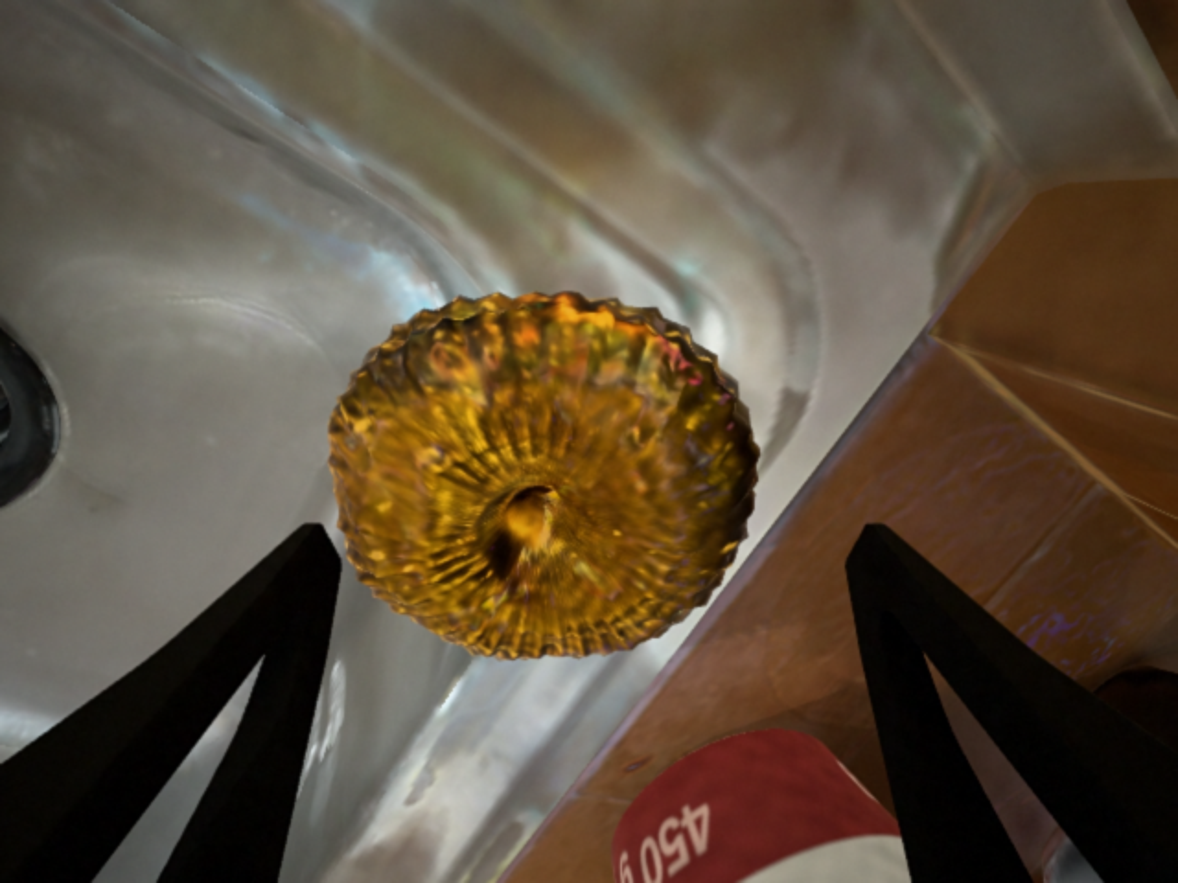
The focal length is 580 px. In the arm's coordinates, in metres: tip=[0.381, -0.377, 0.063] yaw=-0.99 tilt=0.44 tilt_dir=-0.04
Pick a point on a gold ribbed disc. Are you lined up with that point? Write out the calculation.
Gold ribbed disc: pixel (630, 482)
Going straight down, the gripper lands at: (582, 518)
Error right in the picture ~ 0.007 m
Error up in the picture ~ 0.012 m
Picture right, in the arm's axes = (cos(yaw), sin(yaw)) = (cos(-0.99), sin(-0.99)) = (0.549, -0.836)
Picture up, in the arm's axes = (-sin(yaw), cos(yaw)) = (0.836, 0.549)
Move = error right * picture right + error up * picture up = 0.007 * (0.549, -0.836) + 0.012 * (0.836, 0.549) = (0.014, 0.001) m
New position = tip + move = (0.381, -0.377) + (0.014, 0.001) = (0.395, -0.376) m
Length of the move = sqrt(0.014**2 + 0.001**2) = 0.014 m
Lined up (within 0.02 m)? 0.014 < 0.02, so yes
